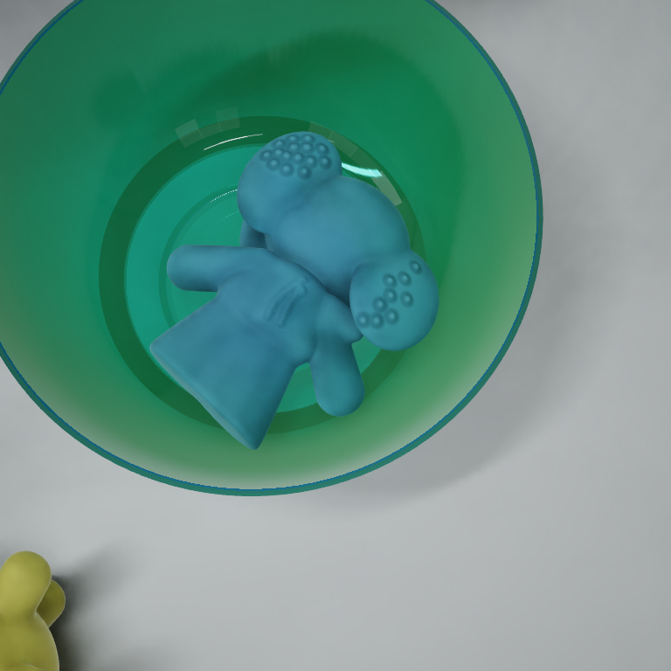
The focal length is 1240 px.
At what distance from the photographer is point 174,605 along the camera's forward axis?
1.259 feet

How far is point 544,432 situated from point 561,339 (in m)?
0.031

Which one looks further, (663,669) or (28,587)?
(663,669)

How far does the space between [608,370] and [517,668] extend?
0.098 meters

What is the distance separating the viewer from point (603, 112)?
420 mm

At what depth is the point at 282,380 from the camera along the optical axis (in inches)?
14.36

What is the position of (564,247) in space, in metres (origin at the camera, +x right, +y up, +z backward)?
(0.076, 0.029, -0.410)

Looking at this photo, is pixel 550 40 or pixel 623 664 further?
pixel 550 40

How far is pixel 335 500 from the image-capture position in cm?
39.1

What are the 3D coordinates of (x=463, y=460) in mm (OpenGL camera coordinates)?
(41, -40, -395)

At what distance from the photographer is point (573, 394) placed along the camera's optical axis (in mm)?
400

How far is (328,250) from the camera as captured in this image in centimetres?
37.0

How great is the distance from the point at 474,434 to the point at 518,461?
0.053 feet

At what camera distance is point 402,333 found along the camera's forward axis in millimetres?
367

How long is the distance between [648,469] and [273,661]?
132mm

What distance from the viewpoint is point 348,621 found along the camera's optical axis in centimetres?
38.4

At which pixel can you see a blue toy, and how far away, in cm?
(317,295), 36.7 cm

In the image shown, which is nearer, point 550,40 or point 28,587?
point 28,587
